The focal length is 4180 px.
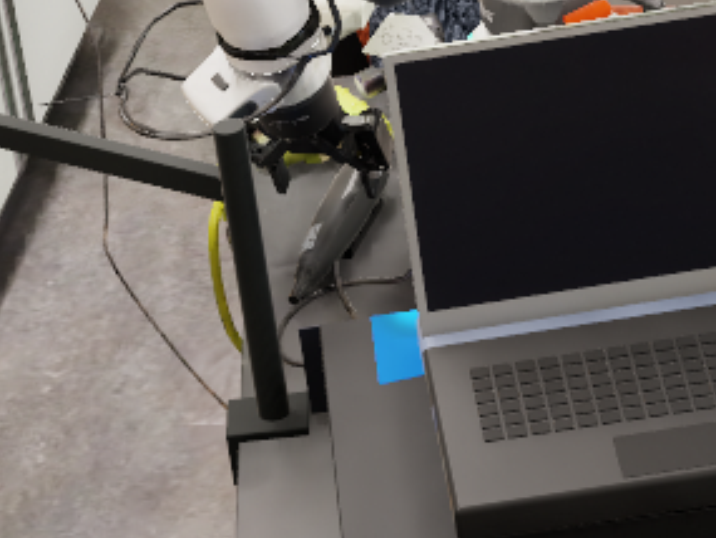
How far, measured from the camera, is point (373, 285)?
3795 mm

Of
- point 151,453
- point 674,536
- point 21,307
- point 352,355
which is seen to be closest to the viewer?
point 674,536

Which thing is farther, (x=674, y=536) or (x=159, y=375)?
(x=159, y=375)

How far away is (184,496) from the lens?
4878mm

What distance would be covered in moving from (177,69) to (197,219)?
0.427m

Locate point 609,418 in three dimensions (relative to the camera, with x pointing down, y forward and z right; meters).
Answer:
(0.119, 3.330, 0.200)

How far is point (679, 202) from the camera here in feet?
11.261

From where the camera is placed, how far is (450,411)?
3.371 m

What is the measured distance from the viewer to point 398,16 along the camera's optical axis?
4014 mm

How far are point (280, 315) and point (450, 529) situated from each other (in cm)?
52.9

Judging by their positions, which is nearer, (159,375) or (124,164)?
(124,164)

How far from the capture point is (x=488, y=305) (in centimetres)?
346.3

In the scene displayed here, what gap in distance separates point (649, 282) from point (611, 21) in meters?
0.244

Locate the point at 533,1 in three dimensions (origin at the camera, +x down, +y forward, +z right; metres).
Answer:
(-0.245, 3.823, 0.161)

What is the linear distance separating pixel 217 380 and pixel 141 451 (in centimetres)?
16.5

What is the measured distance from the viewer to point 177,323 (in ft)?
17.112

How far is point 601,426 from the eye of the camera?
3.325m

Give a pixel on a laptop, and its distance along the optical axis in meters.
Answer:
[634, 204], 3.430 meters
